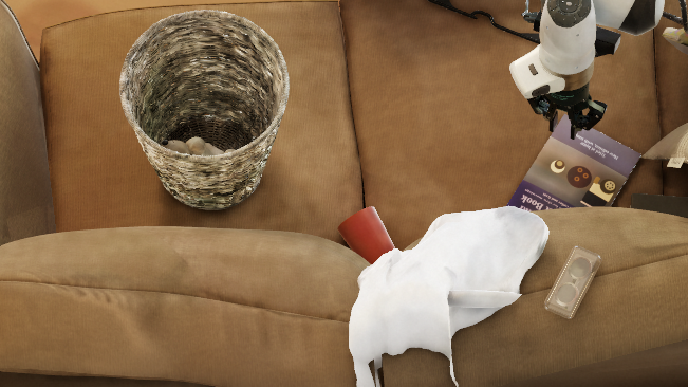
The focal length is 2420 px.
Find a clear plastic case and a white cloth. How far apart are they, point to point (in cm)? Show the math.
Clear plastic case: at (576, 266), depth ≈ 360.2 cm
White cloth: at (401, 301), depth ≈ 348.7 cm
Gap across the image ≈ 26.4 cm
Depth gap = 360.2 − 348.7 = 11.5 cm
Straight-line distance = √(gap across the image² + depth gap²) = √(26.4² + 11.5²) = 28.8 cm
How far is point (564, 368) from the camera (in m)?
3.59
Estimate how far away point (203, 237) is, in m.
3.69
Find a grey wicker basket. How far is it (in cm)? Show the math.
Location: (201, 186)
Opposite edges: (169, 192), (228, 12)
Size in pixels = √((228 − 169)² + (192 − 12)²) = 189 px
Physical size ≈ 32.7 cm
Depth = focal length × physical size ÷ size in pixels = 2420 × 32.7 ÷ 189 = 418.7 cm
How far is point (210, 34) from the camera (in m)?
4.04
